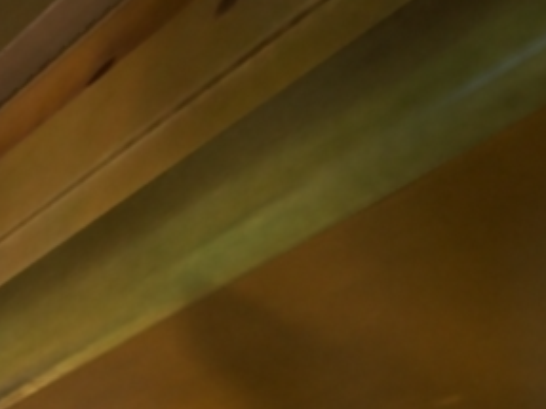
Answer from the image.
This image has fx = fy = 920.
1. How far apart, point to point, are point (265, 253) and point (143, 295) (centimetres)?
Estimated: 2.6 centimetres.
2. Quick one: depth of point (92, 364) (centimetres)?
Maybe 17.6 centimetres.
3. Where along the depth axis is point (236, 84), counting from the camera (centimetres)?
Its depth is about 29.0 centimetres.
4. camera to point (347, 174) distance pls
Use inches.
It's about 5.7 inches away.
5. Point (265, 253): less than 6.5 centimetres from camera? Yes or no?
No.
